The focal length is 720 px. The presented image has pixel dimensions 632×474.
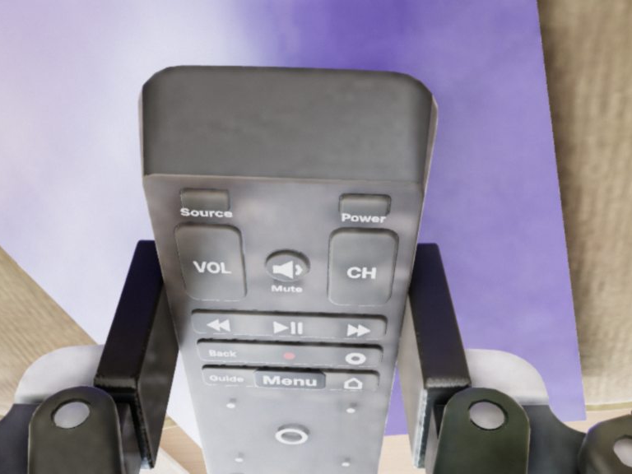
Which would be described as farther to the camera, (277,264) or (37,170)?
(37,170)

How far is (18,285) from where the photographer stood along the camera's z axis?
0.241 meters

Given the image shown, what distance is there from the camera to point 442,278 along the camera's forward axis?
0.416 ft

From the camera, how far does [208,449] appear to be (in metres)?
0.171

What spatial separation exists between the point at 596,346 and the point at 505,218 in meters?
0.089

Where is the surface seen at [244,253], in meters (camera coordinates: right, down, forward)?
(-0.012, 0.003, 0.118)

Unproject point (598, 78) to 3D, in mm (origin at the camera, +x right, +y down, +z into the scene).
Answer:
(64, -36, 162)

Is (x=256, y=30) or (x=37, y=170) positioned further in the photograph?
(x=37, y=170)

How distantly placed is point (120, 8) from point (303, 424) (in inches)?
3.80

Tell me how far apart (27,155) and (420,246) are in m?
0.104

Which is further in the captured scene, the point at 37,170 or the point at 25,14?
the point at 37,170

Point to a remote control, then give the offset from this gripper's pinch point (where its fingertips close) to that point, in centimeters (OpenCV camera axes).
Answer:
(260,237), offset (-0.4, -0.8, -3.0)

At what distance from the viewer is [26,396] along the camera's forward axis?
0.108 m

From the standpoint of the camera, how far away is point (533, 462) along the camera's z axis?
0.100 meters

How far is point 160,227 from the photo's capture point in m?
0.114

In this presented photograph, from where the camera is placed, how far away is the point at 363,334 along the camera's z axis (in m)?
0.132

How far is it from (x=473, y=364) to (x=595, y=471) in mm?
26

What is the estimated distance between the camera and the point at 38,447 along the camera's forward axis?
0.311ft
